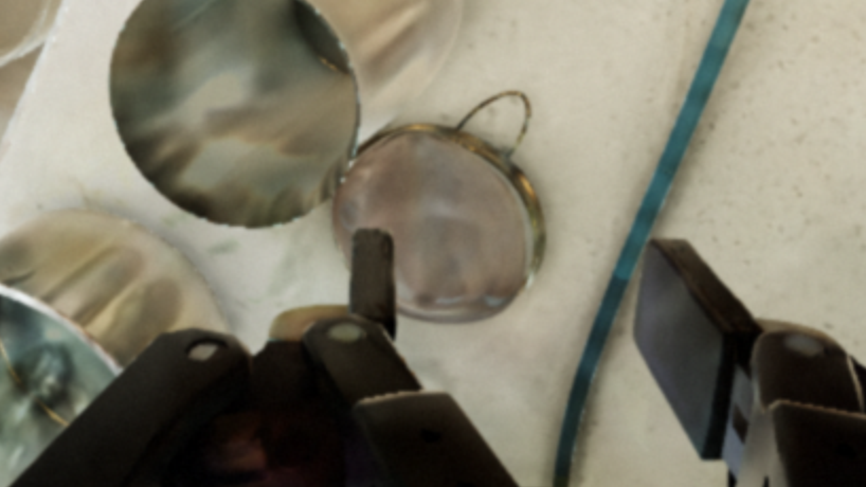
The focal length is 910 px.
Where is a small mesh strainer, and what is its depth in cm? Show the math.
Position in the image: (473, 278)
Edge pixels: (330, 227), (539, 201)
Size in the image = √((539 - 330)² + (227 - 201)²) = 211 px
Physical size ≈ 9.8 cm
Distance = focal length × physical size / size in the image = 910 × 9.8 / 211 = 42.3 cm
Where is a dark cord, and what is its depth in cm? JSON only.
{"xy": [723, 37], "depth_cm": 34.5}
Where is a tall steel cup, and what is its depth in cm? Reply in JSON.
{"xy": [346, 15], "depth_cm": 27.4}
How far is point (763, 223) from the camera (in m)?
0.391
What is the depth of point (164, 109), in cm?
29.8
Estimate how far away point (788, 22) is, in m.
0.359
